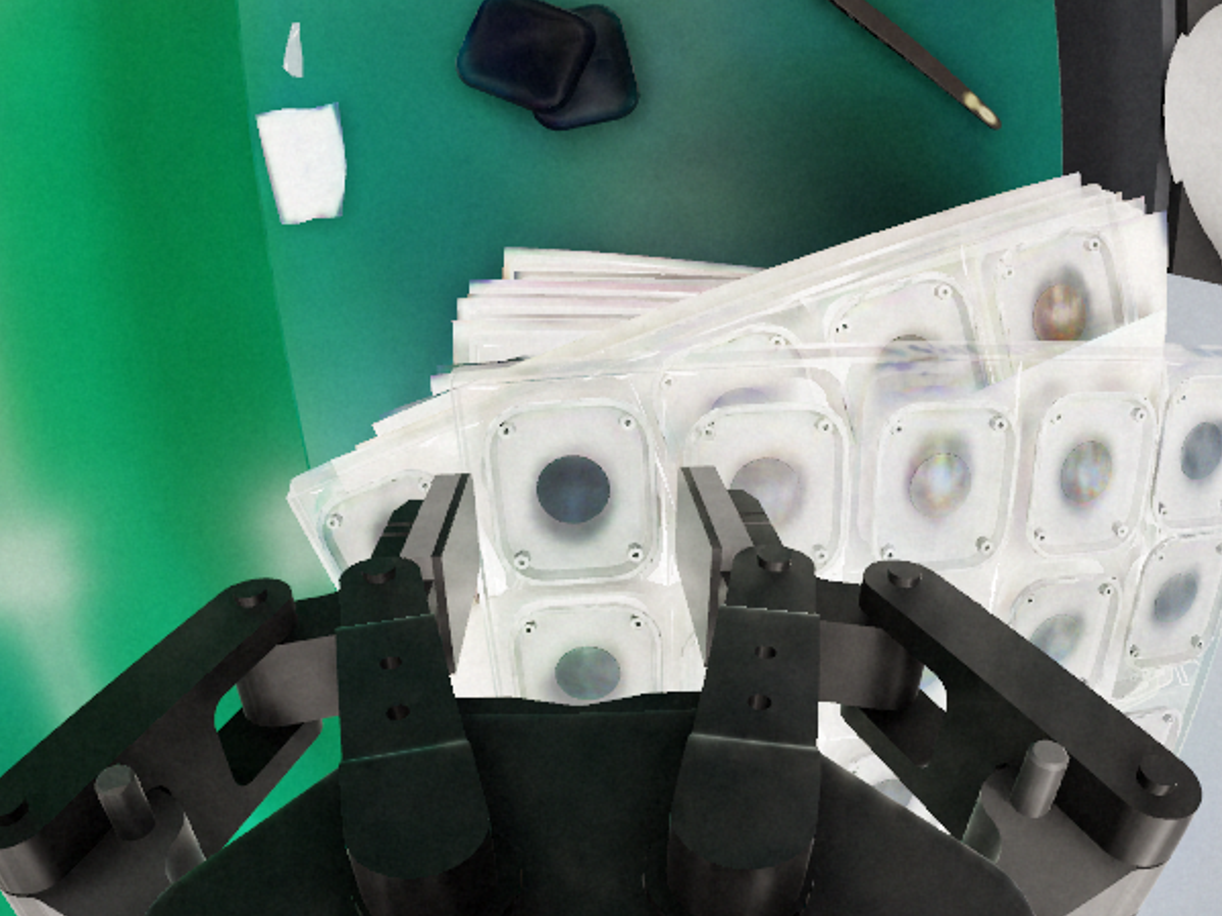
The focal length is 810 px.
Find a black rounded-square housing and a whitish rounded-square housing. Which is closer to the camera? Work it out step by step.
Black rounded-square housing: at (498, 62), depth ≈ 26.4 cm
Whitish rounded-square housing: at (566, 498), depth ≈ 17.4 cm
Compare the depths: 17.4 < 26.4
Closer to the camera: whitish rounded-square housing
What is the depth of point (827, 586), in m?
0.117
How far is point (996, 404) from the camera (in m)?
0.157
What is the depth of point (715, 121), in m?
0.286
